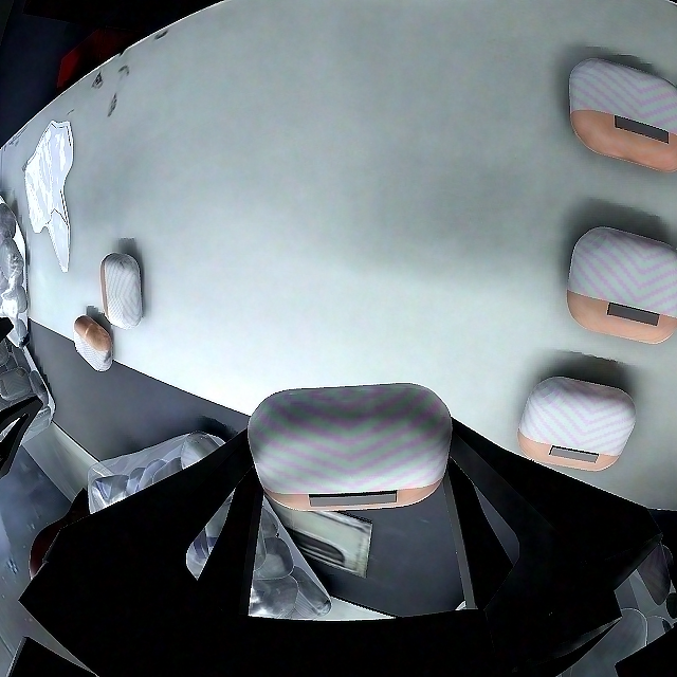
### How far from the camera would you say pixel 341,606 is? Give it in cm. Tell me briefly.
Seen from the camera, pixel 341,606 lies at a depth of 28.6 cm.

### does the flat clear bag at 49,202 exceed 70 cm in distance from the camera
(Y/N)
N

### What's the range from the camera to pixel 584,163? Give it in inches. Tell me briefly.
Pixel 584,163 appears at a camera distance of 4.6 in.

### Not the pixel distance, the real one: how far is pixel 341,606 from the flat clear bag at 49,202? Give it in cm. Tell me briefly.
The estimated distance from the flat clear bag at 49,202 to pixel 341,606 is 54.7 cm.

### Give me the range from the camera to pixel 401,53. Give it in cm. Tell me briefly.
Relative to the camera, pixel 401,53 sits at a depth of 13.1 cm.

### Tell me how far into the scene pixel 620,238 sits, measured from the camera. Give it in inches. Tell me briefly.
The z-distance from the camera to pixel 620,238 is 4.2 in.

